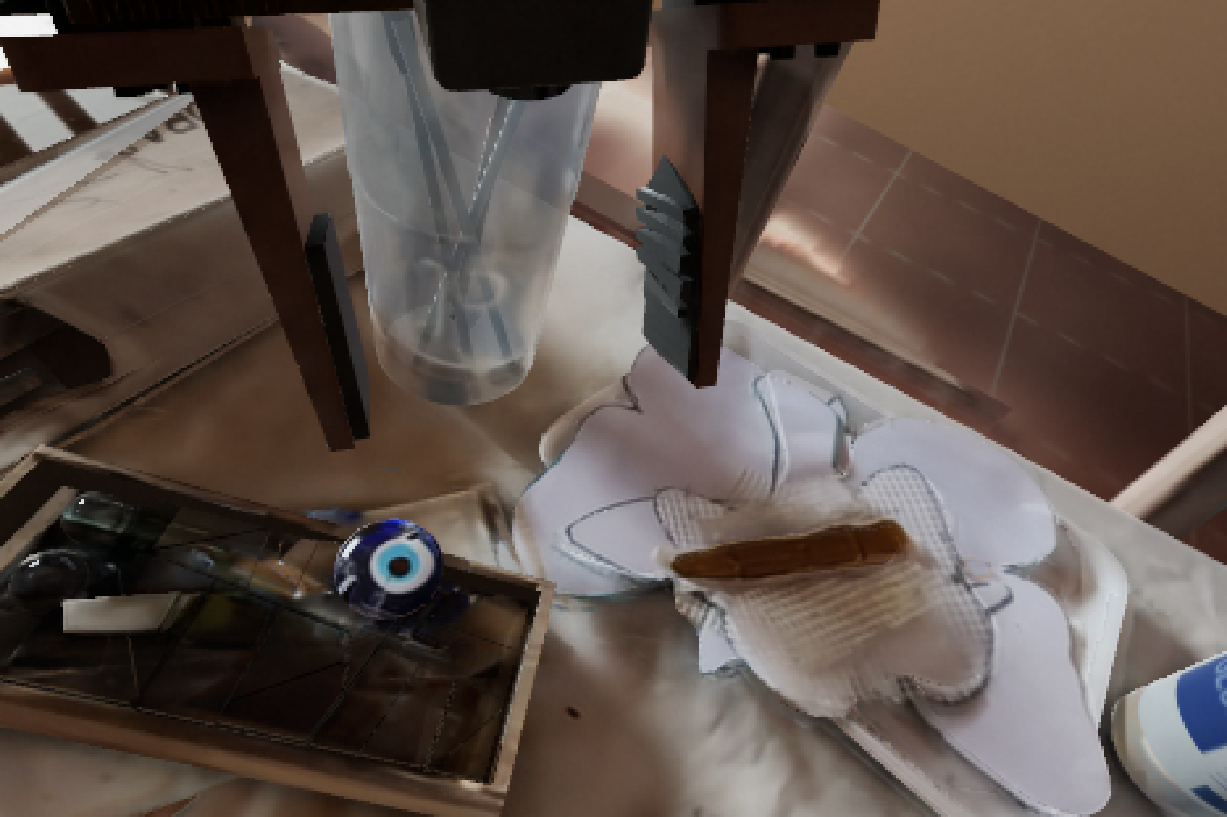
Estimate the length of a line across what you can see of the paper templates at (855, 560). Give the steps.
True size ≈ 27.5 cm
Endpoints: (567, 450), (1076, 645)
Size in pixels = √((1076 − 567)² + (645 − 450)²) = 545 px
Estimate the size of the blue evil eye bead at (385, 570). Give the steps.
True size ≈ 4.0 cm
Endpoints: (350, 606), (426, 530)
Size in pixels = √((426 − 350)² + (606 − 530)²) = 107 px
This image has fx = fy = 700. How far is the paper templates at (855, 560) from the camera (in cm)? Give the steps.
Depth = focal length × true size ÷ size in pixels = 700 × 27.5 ÷ 545 = 35.3 cm
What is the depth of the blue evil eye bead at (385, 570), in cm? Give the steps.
Depth = focal length × true size ÷ size in pixels = 700 × 4.0 ÷ 107 = 26.2 cm
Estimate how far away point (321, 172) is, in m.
0.378
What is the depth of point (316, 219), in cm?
12.6
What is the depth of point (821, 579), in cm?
34.1
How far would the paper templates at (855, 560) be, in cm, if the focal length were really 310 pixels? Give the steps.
Depth = focal length × true size ÷ size in pixels = 310 × 27.5 ÷ 545 = 15.6 cm
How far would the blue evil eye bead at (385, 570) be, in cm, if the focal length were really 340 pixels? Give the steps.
Depth = focal length × true size ÷ size in pixels = 340 × 4.0 ÷ 107 = 12.7 cm
